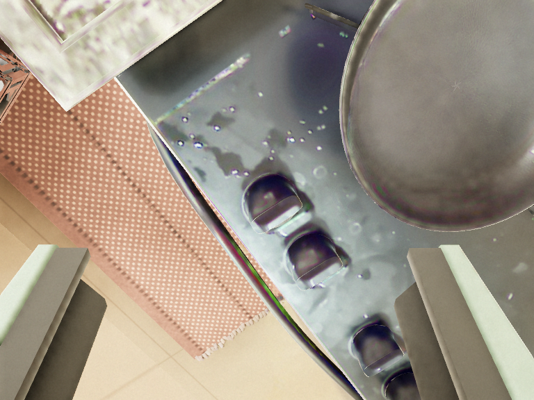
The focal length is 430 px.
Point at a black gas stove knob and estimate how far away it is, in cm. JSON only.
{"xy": [386, 351], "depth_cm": 39.5}
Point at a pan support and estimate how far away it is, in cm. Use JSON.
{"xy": [336, 19], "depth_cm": 25.9}
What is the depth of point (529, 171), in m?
0.306
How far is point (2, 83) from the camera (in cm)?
64.6
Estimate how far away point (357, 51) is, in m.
0.259
